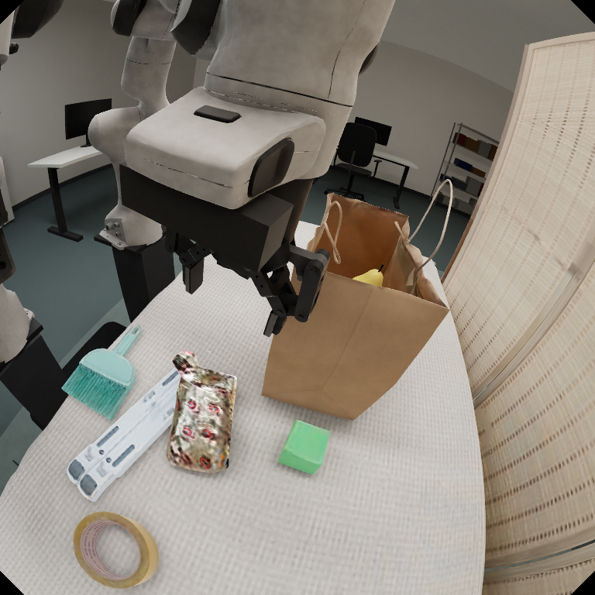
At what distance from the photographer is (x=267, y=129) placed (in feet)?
0.322

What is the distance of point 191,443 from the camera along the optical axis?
314 mm

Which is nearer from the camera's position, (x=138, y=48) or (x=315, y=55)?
(x=315, y=55)

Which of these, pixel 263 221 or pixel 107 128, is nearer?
pixel 263 221

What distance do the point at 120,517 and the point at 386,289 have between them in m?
0.402

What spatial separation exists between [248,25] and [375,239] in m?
0.482

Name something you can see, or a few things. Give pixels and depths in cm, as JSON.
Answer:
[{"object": "white folding laptop stand", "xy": [122, 447], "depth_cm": 29.6}, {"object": "yellowish tape roll", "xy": [146, 555], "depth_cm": 17.8}, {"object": "green block", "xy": [304, 437], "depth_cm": 34.0}, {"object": "shiny snack packet", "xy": [201, 447], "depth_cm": 31.4}, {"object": "teal hand brush", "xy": [80, 386], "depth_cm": 35.0}, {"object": "paper bag", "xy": [335, 377], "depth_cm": 34.5}]

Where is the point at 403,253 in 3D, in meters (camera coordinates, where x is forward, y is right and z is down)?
(0.415, 0.167, -0.069)

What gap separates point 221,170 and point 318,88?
6.5 centimetres

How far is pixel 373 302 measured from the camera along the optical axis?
0.923ft

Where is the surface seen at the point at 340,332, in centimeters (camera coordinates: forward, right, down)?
(30.6, 4.8, 3.9)

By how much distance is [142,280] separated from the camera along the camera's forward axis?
2.449 feet

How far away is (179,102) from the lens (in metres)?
0.104

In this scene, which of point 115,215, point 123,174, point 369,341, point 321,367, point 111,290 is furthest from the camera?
point 111,290

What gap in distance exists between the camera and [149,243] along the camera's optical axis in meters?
0.715

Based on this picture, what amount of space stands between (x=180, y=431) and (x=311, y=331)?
225 mm

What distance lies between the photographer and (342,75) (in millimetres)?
104

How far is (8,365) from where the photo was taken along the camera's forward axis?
0.327 m
